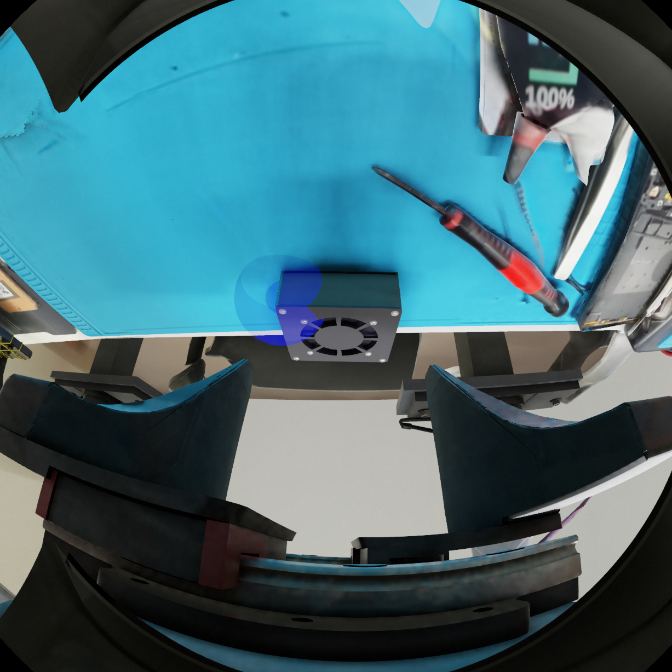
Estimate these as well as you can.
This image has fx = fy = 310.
Query: distance from the point at 199,75 to the dark grey cooling fan at 325,326?
Result: That's roughly 13 cm.
Query: What depth does the camera see the dark grey cooling fan at 325,326 at?
Result: Estimated at 17 cm.
Query: Give me the direct distance from the point at 450,273 to the point at 189,631.
Result: That's roughly 17 cm.
Query: What's the depth of the point at 202,262 in this frame?
Result: Looks like 16 cm.
